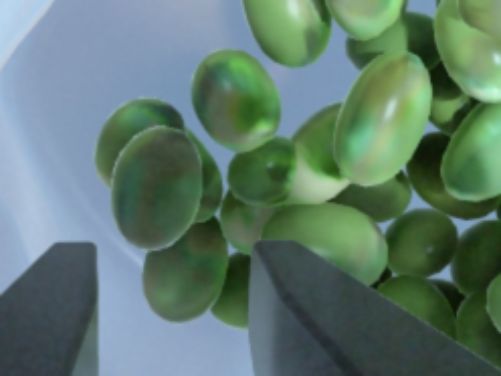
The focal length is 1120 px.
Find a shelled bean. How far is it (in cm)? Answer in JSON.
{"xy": [138, 184], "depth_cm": 12.2}
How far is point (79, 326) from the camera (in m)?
0.08
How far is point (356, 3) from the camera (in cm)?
12.1
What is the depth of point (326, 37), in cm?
12.9
